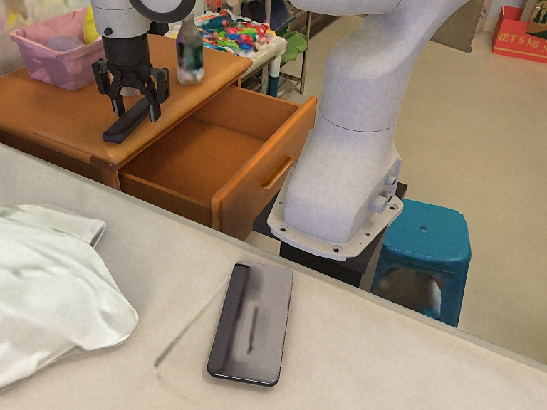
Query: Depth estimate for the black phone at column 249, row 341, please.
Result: 21.9 inches
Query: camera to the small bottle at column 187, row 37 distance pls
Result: 40.7 inches
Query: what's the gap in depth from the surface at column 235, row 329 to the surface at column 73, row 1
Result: 25.3 inches
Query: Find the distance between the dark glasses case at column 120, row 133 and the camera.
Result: 35.4 inches
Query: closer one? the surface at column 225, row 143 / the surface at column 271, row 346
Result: the surface at column 271, row 346
